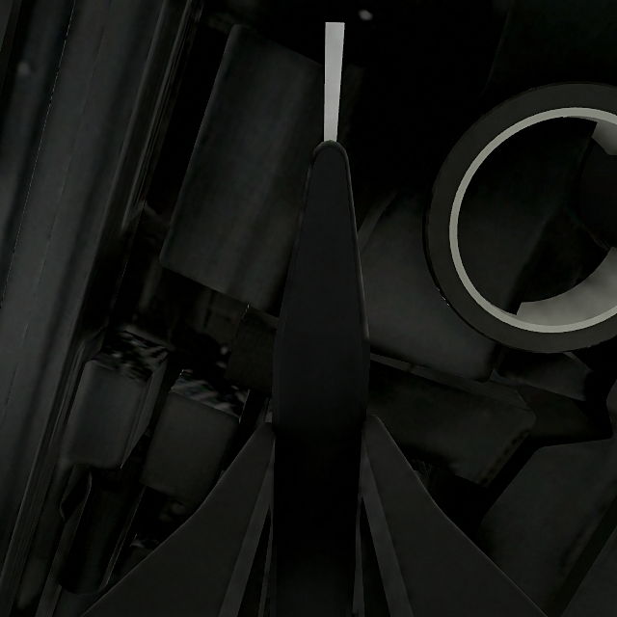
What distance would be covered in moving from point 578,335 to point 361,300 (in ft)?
0.158

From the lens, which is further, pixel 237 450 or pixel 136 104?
pixel 237 450

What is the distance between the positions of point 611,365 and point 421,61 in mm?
77

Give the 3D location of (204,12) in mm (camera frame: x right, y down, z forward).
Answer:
(-22, -63, 126)

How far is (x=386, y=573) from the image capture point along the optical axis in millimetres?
74

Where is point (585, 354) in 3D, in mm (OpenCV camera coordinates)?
(65, 11, 138)

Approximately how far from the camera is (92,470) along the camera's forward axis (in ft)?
0.502

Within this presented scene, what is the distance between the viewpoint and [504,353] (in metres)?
0.131

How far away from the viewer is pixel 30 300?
0.118 meters

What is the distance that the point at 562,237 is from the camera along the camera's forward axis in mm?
137

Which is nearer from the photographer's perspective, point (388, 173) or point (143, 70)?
point (143, 70)

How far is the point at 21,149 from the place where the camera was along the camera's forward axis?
0.358 feet

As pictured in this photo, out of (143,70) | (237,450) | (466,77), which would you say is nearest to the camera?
(143,70)

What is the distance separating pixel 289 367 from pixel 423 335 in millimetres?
34

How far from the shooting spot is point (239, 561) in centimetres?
7.2

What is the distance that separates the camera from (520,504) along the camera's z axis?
0.433 ft

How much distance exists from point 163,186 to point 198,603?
98mm
